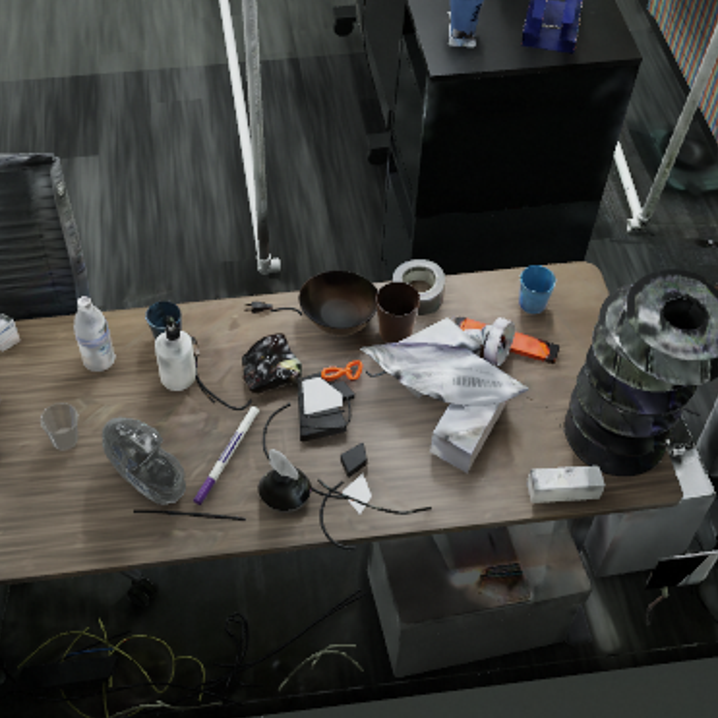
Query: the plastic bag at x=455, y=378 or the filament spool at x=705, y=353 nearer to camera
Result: the filament spool
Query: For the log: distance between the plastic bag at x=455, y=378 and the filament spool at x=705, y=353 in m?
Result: 0.52 m
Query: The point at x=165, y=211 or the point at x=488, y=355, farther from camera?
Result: the point at x=165, y=211
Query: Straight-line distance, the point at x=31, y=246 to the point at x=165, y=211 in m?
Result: 1.25 m
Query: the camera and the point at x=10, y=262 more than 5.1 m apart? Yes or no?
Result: no
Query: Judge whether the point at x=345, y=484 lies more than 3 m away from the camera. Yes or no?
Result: no
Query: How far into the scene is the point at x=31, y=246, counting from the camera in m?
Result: 2.40 m
